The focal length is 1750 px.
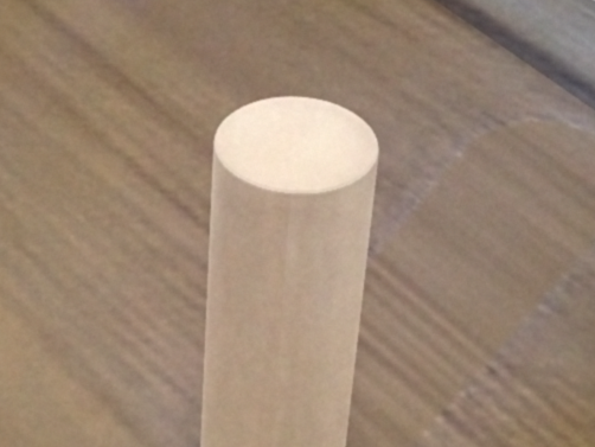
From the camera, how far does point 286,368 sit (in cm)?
32.7

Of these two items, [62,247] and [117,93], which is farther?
[117,93]

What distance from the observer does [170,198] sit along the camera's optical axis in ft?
1.465

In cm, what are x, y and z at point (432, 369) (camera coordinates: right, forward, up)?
(3.1, 40.2, -3.4)

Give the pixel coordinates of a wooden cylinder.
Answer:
(282,171)

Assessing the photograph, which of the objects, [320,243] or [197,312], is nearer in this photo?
[320,243]

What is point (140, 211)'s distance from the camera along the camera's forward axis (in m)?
0.442

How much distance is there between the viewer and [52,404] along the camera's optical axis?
38.6 centimetres

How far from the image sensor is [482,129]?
47.8 centimetres

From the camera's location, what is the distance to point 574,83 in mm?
503

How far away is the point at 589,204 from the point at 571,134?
0.102 ft

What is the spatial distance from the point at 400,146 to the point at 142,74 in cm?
7.7

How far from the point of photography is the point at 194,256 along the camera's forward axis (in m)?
0.429

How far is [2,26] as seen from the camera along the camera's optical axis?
1.661ft

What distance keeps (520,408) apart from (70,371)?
0.102m

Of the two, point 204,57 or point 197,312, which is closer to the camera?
point 197,312

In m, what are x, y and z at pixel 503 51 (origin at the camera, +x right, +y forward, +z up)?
(0.060, 0.509, 0.050)

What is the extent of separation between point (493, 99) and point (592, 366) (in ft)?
0.359
